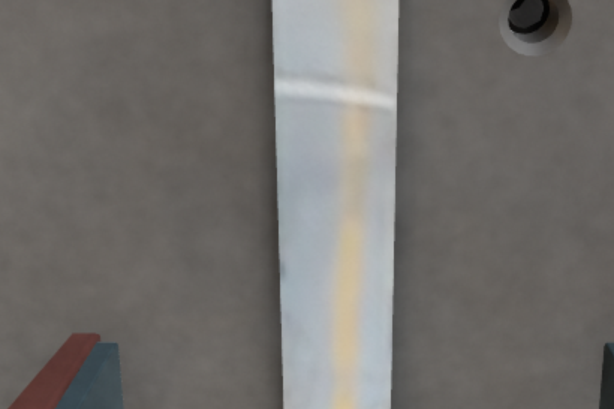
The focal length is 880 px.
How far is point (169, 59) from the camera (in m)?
0.15
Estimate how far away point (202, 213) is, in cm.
16.5
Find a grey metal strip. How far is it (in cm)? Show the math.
Position in the image: (319, 27)
Opposite edges: (277, 161), (395, 161)
Size in the image = 395 - 277 = 118 px
True size ≈ 2.1 cm
Depth = focal length · true size / size in the image = 880 · 2.1 / 118 = 15.7 cm
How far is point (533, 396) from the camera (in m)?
0.18
